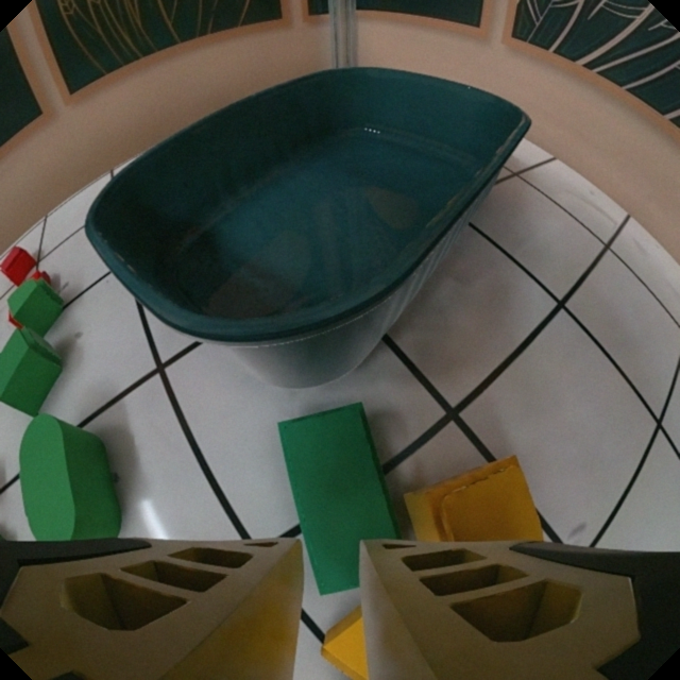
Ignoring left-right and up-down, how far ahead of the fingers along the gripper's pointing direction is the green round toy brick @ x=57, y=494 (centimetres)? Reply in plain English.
Along where the gripper points, the separation between its tips and the green round toy brick @ x=57, y=494 is 2.2 centimetres.
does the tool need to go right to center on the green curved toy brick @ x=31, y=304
no
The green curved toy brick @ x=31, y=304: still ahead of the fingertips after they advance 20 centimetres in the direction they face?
no
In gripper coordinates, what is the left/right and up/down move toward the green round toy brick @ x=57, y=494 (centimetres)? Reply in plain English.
To line the gripper up with the green round toy brick @ x=57, y=494 in its own frame, it should move 11.2 centimetres to the left and 1.1 centimetres down.
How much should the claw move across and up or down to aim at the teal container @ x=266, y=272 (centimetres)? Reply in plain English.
The lateral and vertical move bringing the gripper in line with the teal container @ x=266, y=272 is 3.7 centimetres to the left and 9.4 centimetres up.
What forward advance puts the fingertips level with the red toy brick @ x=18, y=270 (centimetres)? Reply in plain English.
The approach-axis offset between the TCP and the red toy brick @ x=18, y=270 is 10.9 centimetres.
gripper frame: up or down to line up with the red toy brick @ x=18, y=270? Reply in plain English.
In the gripper's frame, pointing straight at the red toy brick @ x=18, y=270 requires the gripper to move up.
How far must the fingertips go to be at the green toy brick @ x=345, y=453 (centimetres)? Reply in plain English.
Measured at the fingertips, my distance to the green toy brick @ x=345, y=453 is 4.1 centimetres.
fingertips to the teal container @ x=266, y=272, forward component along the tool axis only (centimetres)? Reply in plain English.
In the gripper's forward direction, the gap from the tips to the teal container @ x=266, y=272 measures 9.3 centimetres.
